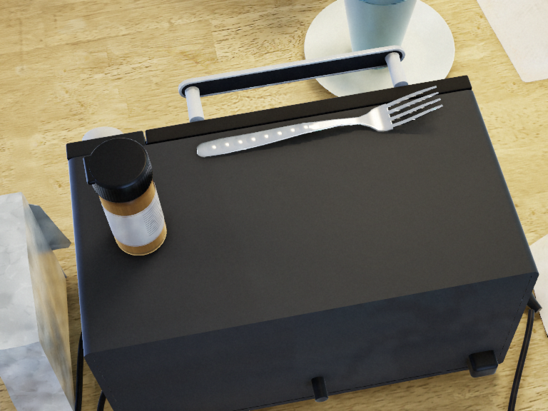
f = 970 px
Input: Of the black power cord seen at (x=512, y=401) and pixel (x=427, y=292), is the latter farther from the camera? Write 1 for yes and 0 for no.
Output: 0
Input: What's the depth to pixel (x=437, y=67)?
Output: 1104 mm.
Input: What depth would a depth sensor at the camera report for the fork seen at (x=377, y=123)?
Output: 830 mm.
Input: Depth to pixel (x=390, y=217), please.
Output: Roughly 785 mm from the viewpoint.
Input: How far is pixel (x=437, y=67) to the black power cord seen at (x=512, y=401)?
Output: Roughly 395 mm.
